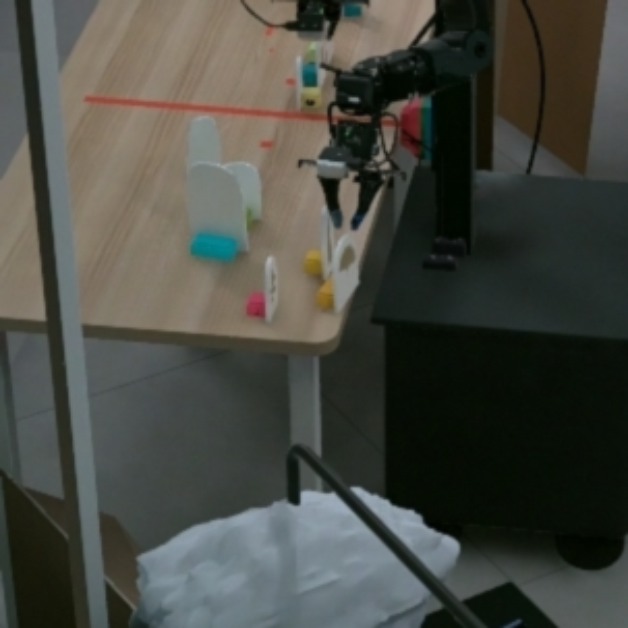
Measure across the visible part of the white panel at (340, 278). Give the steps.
True size ~ 10.8 cm
Edge pixels: (329, 308), (356, 242)
Size in the image = sqrt((356 - 329)**2 + (308 - 242)**2) = 71 px
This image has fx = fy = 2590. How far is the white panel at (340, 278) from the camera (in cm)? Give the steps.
Distance from the camera = focal length * true size / size in the image = 2590 * 10.8 / 71 = 394.0 cm
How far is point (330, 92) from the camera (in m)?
4.39
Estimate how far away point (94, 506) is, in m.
3.43
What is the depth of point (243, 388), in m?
4.97
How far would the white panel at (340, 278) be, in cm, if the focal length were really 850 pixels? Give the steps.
Distance from the camera = focal length * true size / size in the image = 850 * 10.8 / 71 = 129.3 cm
